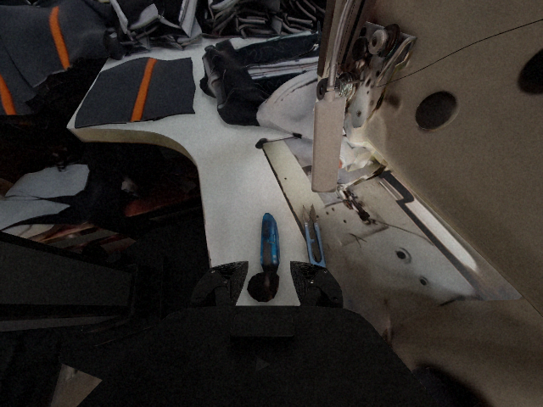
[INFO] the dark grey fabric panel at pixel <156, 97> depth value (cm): 47.2
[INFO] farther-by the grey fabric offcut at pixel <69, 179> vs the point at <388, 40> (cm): 67.7
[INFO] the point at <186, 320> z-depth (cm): 6.1
